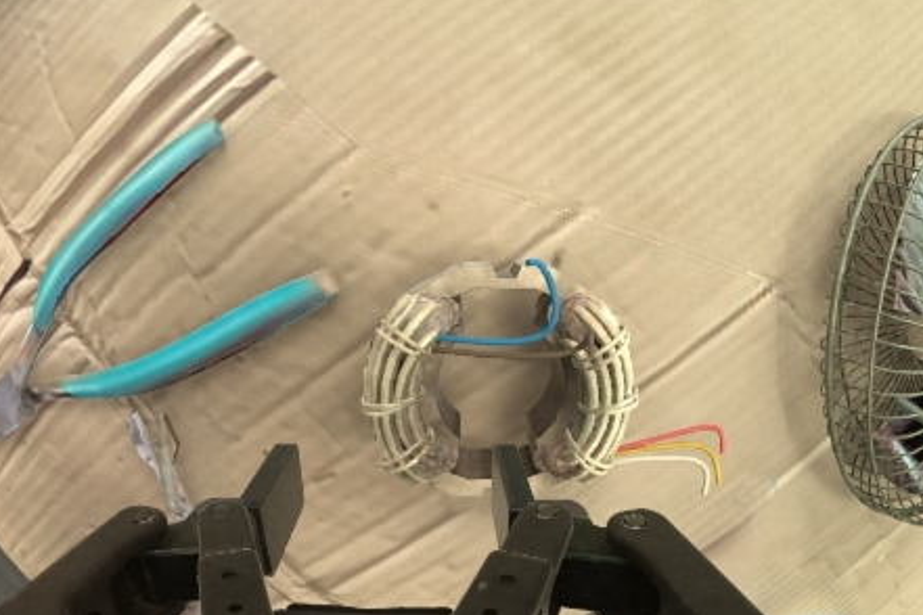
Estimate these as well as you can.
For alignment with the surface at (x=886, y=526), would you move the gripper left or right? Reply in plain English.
Right!
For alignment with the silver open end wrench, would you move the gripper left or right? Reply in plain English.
Left!
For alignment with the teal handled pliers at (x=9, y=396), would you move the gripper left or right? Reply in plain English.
Left!
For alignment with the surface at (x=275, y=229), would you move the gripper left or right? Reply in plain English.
Left!
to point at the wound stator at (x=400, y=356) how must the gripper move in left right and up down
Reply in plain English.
Shift it 0.0 in right and 1.2 in up.
